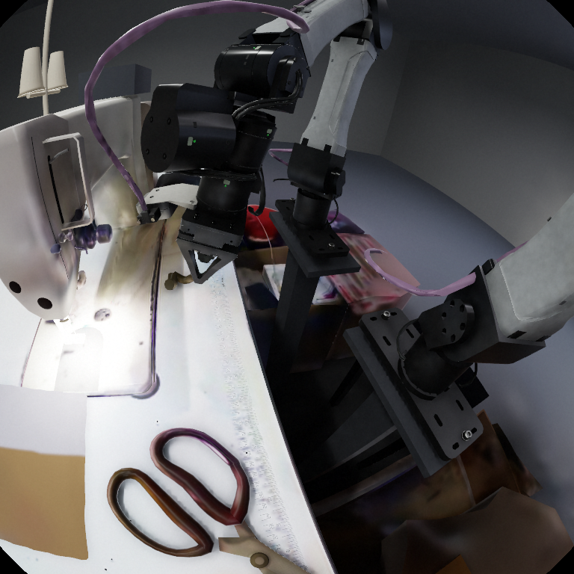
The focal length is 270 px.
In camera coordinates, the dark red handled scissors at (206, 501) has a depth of 16 cm.
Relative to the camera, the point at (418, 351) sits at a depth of 23 cm.
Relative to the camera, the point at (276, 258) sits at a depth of 110 cm.
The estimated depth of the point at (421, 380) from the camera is 23 cm.
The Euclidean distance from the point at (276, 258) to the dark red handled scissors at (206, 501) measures 99 cm.
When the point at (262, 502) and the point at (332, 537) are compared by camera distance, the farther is the point at (332, 537).
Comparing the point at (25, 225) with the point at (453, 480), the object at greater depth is the point at (453, 480).
